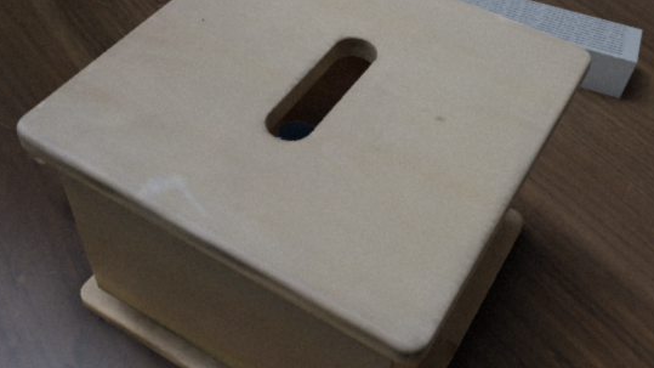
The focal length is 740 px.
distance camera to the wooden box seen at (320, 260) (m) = 0.213
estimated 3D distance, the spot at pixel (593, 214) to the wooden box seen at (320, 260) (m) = 0.210
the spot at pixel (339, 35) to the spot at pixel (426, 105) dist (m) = 0.046
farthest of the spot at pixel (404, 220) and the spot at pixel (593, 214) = spot at pixel (593, 214)
